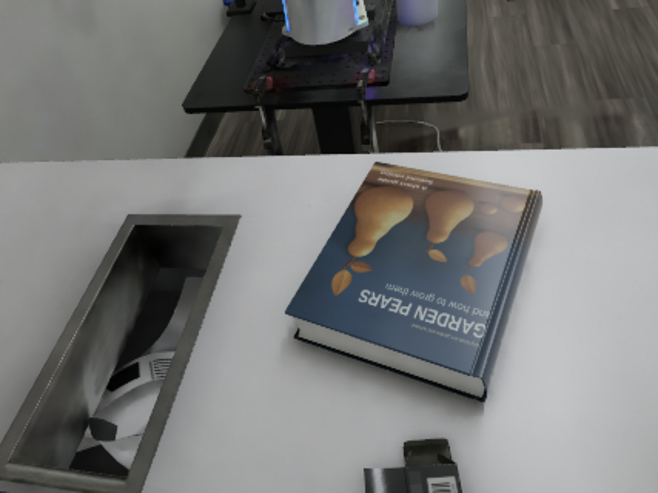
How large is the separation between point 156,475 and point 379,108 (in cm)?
201.6

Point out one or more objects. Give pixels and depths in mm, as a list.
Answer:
- blue hardcover book (436, 319): 471 mm

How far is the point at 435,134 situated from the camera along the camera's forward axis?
209.3 centimetres

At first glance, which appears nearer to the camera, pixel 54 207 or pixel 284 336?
pixel 284 336

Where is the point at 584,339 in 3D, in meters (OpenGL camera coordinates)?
(0.238, -0.087, -0.486)

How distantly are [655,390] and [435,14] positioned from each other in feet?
3.150

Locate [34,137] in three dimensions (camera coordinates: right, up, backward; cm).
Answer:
(-75.3, 27.8, -131.7)

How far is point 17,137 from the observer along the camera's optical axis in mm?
1265

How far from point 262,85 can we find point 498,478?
854 millimetres

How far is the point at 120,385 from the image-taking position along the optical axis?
2.216ft

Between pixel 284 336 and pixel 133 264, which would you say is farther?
pixel 133 264

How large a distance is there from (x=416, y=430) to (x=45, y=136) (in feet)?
4.262

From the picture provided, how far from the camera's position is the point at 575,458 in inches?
16.53

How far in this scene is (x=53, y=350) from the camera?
1.867 ft

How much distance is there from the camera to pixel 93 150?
5.053 feet

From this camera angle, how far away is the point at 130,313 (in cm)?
68.2

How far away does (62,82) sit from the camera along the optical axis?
141.1 cm

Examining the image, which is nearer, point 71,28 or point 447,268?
point 447,268
